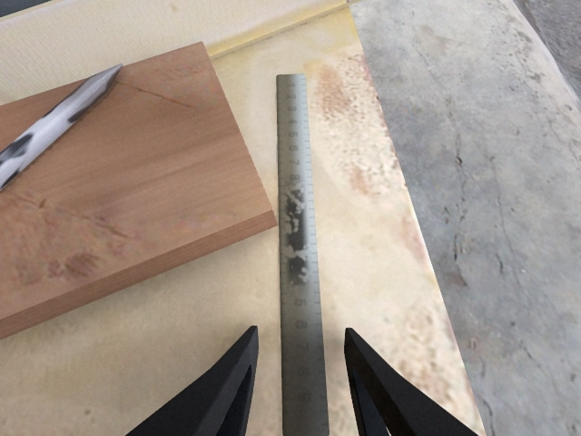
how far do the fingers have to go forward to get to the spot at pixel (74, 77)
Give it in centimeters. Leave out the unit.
7

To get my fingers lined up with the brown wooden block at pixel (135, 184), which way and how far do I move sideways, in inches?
3 left

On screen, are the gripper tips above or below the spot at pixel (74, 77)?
below

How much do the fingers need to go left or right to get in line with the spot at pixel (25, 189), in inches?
5 left

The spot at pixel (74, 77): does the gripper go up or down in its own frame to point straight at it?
up

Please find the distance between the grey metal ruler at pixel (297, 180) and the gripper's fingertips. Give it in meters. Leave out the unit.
0.08

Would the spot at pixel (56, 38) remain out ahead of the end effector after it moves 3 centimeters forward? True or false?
true

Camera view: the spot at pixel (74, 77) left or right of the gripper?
left

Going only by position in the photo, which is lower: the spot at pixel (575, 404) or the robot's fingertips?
the spot at pixel (575, 404)

